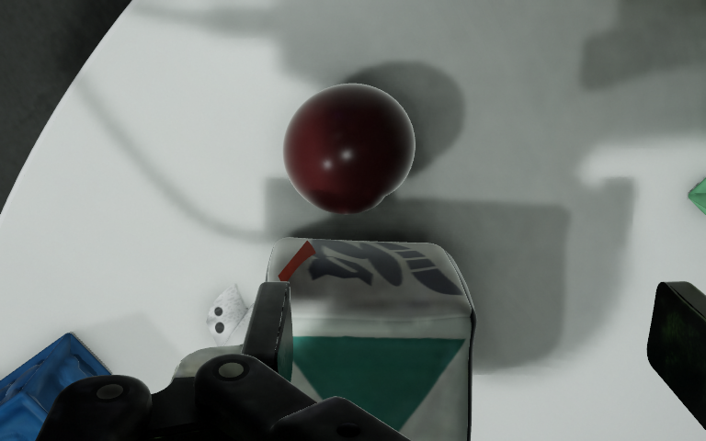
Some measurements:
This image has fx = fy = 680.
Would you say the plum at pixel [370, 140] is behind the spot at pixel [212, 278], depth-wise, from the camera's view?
no
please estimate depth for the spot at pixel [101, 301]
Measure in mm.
I'd say 328 mm.
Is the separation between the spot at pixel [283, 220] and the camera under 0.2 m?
no
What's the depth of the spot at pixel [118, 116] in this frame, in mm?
Approximately 298 mm.
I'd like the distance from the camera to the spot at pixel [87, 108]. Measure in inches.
I'd say 11.7 in.
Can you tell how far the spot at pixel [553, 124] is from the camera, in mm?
304 mm, roughly.
